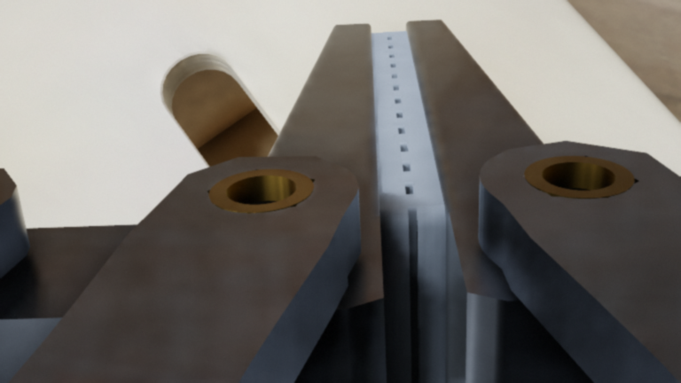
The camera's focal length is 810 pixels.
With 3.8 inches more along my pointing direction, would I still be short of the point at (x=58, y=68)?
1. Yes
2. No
2. No
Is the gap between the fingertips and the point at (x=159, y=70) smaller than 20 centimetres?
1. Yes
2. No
1. Yes
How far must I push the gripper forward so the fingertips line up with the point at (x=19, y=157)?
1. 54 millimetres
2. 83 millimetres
1. 54 millimetres
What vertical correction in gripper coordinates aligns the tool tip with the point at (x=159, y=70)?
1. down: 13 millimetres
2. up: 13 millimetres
1. down: 13 millimetres
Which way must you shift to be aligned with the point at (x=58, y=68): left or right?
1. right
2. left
2. left
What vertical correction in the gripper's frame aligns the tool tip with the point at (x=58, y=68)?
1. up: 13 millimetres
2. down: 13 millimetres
2. down: 13 millimetres
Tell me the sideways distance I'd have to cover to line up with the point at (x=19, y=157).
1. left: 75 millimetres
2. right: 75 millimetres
1. left: 75 millimetres
